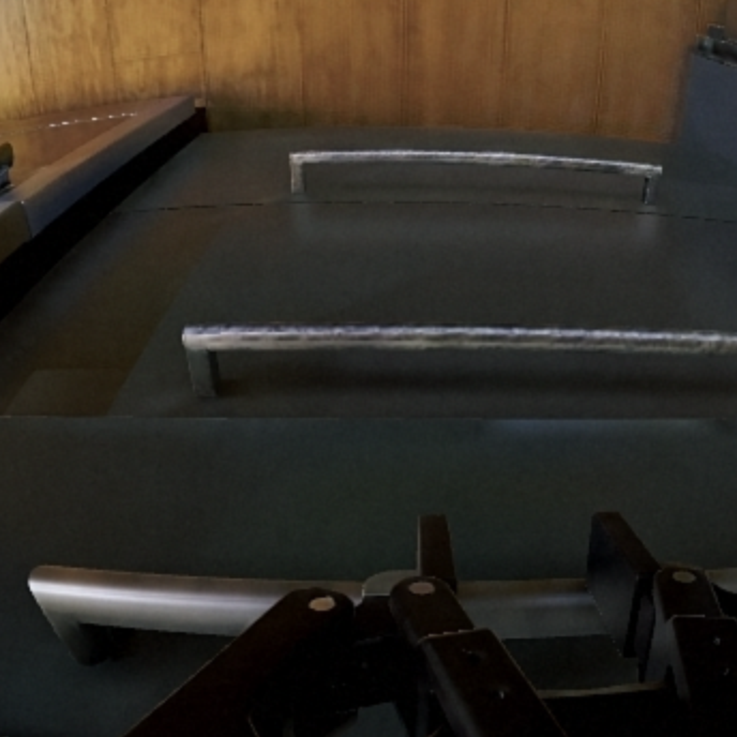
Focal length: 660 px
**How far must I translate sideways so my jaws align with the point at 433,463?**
Left 0.7 in.

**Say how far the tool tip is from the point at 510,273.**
11.4 in.

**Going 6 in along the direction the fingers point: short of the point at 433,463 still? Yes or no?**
No.

